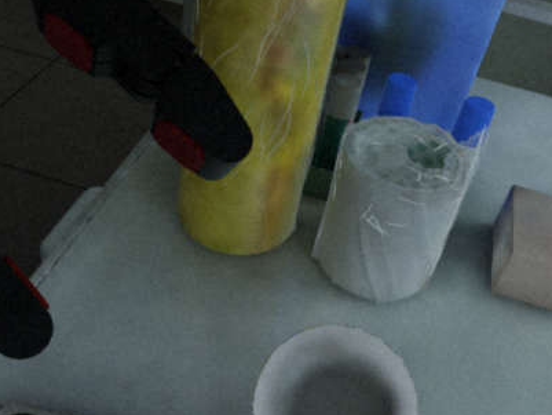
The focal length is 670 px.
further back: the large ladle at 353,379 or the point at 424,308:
The point at 424,308
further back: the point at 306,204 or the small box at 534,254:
The point at 306,204
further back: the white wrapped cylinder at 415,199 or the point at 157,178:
The point at 157,178
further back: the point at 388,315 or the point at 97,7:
The point at 388,315
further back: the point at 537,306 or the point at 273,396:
The point at 537,306
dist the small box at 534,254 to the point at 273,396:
24.0 cm
